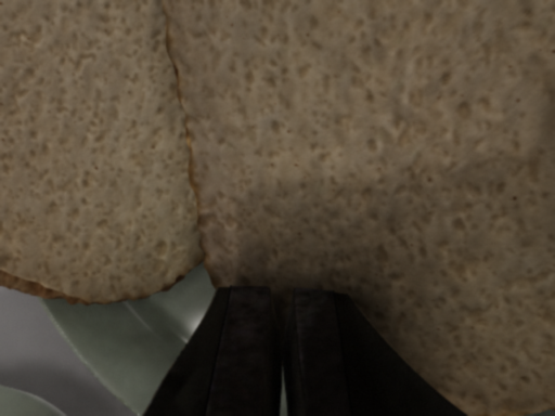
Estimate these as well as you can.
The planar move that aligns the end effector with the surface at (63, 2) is 49 millimeters to the left and 73 millimeters up.
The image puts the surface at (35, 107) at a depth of 116 millimeters.
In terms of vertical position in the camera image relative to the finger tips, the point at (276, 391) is further down.
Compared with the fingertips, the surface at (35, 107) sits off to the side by 59 millimeters to the left.
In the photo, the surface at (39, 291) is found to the left of the gripper.
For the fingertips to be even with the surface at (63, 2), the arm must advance 18 millimeters.
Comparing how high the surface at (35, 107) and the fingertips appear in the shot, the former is higher.
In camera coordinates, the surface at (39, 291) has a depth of 130 millimeters.
